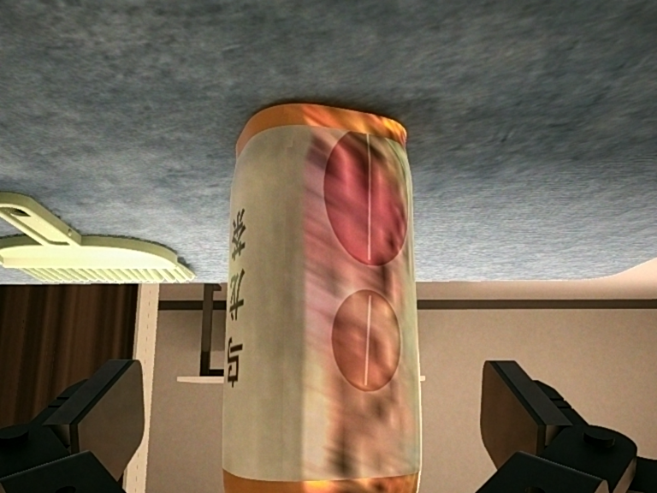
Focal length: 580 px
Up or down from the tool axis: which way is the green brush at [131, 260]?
Down
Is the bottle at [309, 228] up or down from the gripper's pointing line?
Up
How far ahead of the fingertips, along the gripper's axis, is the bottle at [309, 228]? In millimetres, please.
Around 41 mm
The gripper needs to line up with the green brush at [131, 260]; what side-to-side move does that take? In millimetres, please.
Left: 132 mm
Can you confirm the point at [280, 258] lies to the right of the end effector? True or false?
False
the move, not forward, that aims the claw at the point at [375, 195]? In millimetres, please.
Right: 20 mm; up: 46 mm
